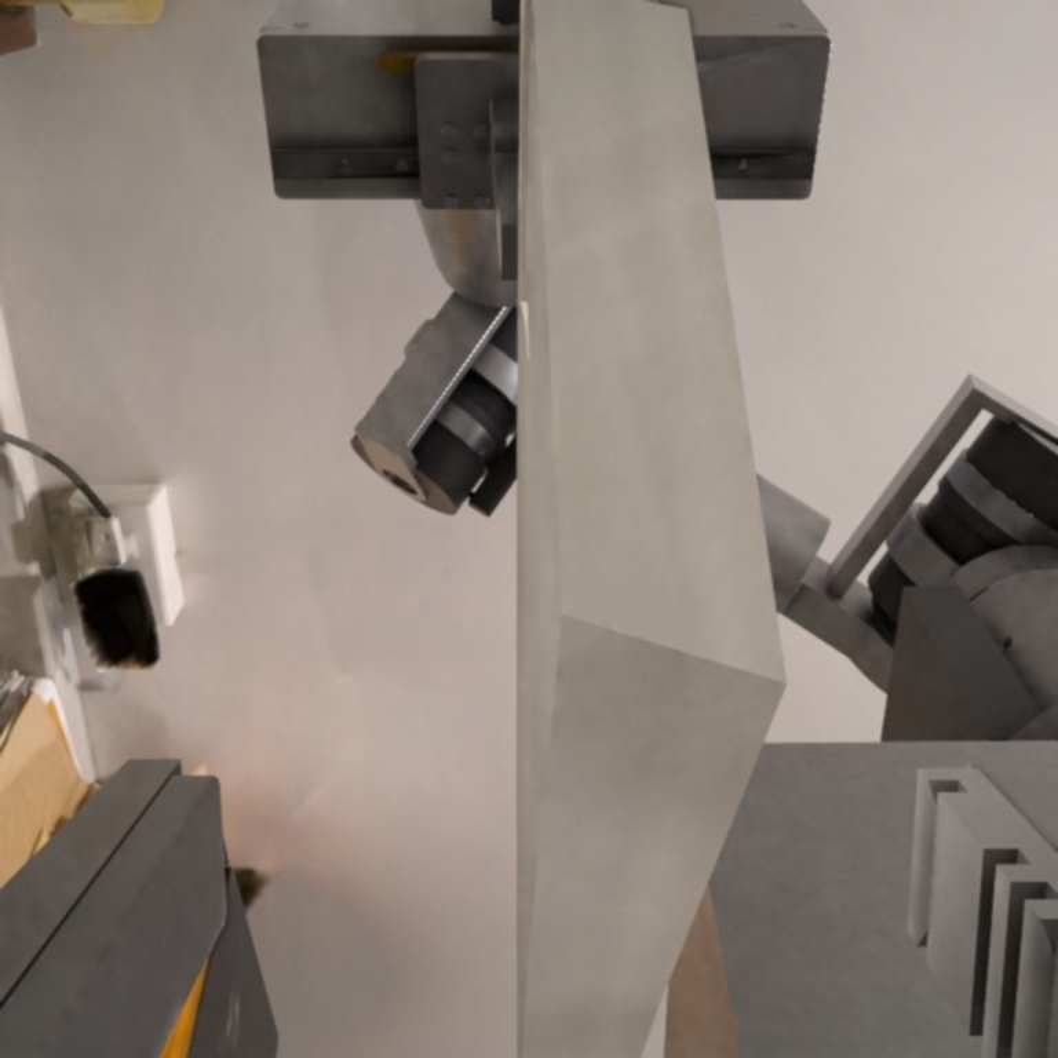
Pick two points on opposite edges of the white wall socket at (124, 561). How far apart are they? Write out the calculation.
Physical size ~ 15.9 cm
Edge pixels: (119, 485), (132, 669)
Apparent size = sqrt((132 - 119)**2 + (669 - 485)**2) = 184 px
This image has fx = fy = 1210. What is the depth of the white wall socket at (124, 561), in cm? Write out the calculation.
Depth = focal length * physical size / apparent size = 1210 * 15.9 / 184 = 104.6 cm
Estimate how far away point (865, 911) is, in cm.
33.4
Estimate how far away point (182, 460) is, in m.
1.052
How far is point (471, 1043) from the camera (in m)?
1.383
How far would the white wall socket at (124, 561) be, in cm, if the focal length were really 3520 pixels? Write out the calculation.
Depth = focal length * physical size / apparent size = 3520 * 15.9 / 184 = 304.2 cm
